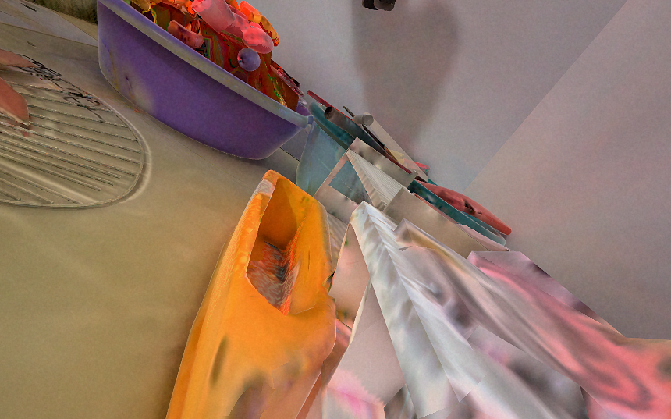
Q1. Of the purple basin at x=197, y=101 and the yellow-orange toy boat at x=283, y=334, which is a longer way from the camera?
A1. The purple basin

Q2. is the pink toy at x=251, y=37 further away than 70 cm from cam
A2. No

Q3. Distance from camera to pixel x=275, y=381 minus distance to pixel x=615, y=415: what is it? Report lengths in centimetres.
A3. Around 3.2 cm

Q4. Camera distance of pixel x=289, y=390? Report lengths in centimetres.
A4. Around 11.2 cm

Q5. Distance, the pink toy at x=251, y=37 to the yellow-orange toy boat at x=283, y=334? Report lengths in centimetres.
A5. Around 35.6 cm

